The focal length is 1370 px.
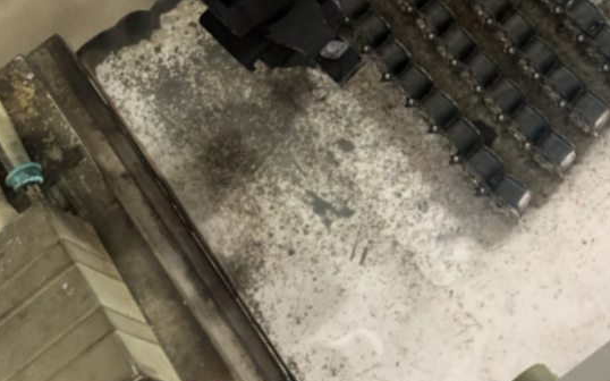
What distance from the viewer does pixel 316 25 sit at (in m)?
0.994

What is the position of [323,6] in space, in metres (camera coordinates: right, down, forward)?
(0.014, -0.138, 1.025)

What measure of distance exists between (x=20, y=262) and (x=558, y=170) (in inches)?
16.72

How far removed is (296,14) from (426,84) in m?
0.149

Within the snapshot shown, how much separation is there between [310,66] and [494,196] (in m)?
0.179

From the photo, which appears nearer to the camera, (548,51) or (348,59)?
(348,59)

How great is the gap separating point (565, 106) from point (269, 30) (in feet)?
0.784

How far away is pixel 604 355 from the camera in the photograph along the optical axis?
62.6 centimetres

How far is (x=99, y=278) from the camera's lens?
1088 millimetres

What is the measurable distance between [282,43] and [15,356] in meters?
0.318

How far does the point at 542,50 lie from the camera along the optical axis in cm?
107.7

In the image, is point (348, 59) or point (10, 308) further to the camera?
point (10, 308)

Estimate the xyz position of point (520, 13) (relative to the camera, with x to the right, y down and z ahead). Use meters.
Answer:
(0.172, -0.141, 1.087)

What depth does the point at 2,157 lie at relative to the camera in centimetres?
117.8

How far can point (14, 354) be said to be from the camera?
1.063 metres

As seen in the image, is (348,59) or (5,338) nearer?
(348,59)

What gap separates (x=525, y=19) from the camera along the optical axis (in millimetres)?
1085

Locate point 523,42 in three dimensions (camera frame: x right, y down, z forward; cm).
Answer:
(17.4, -11.8, 109.0)

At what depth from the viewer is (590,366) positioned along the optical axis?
62.7cm

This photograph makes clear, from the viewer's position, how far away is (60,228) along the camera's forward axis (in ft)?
3.548

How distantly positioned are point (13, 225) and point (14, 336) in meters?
0.088
